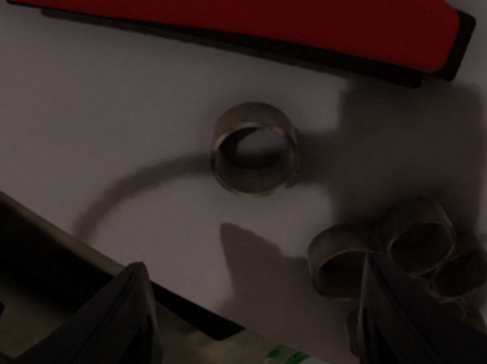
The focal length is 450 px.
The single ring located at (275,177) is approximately 2.4 centimetres in width.
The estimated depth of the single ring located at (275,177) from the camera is 13.7 centimetres.
